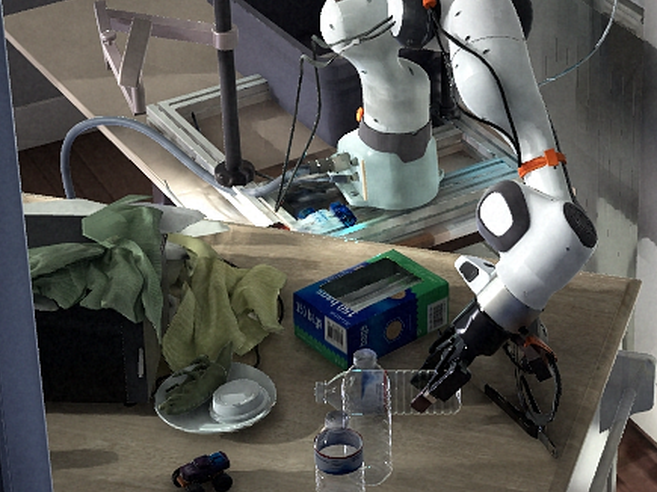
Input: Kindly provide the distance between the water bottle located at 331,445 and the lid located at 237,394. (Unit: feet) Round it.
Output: About 1 foot
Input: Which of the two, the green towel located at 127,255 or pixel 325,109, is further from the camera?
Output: Pixel 325,109
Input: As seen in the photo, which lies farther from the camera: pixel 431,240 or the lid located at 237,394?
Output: Pixel 431,240
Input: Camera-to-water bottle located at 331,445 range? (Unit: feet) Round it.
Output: About 9 feet
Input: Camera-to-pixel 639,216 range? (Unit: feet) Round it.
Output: About 14 feet
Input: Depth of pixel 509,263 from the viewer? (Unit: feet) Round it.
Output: About 9 feet
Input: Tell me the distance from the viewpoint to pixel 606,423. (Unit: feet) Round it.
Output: About 11 feet
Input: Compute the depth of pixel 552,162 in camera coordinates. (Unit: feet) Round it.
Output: About 10 feet
